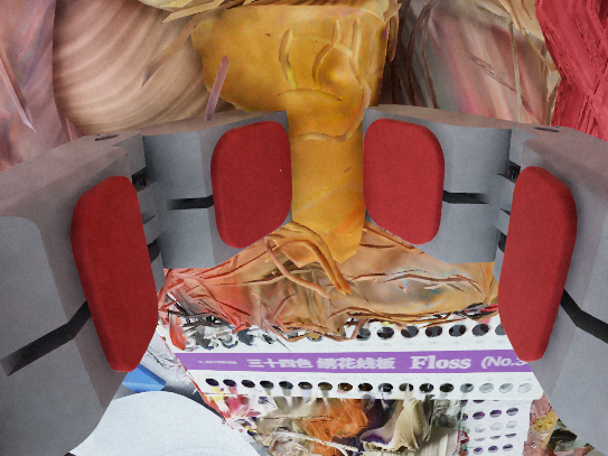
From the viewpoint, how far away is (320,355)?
9.70 inches

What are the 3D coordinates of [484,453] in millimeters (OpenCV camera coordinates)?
(158, 197, 320)

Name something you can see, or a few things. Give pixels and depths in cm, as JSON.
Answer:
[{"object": "white paper sheet", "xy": [200, 452], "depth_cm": 48.1}, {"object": "ochre skein", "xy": [279, 49], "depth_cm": 10.6}]

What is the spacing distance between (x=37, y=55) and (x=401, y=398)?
27.0 cm

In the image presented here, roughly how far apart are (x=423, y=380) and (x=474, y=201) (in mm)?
186

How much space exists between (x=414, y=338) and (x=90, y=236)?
205 mm

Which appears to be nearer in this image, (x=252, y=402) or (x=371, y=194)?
(x=371, y=194)

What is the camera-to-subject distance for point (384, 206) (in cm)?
11.7

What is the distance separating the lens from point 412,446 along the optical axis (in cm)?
26.7

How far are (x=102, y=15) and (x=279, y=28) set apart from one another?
0.148ft

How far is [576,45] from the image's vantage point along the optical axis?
0.302ft

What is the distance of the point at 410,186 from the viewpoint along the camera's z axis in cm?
10.5

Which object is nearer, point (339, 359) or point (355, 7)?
point (355, 7)

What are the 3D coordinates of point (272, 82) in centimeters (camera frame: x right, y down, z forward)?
(-0.9, -4.0, 11.5)

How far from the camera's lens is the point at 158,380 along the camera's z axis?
1.327ft

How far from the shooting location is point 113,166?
0.221ft

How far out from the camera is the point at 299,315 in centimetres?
20.0

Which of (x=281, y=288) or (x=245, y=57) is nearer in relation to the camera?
(x=245, y=57)
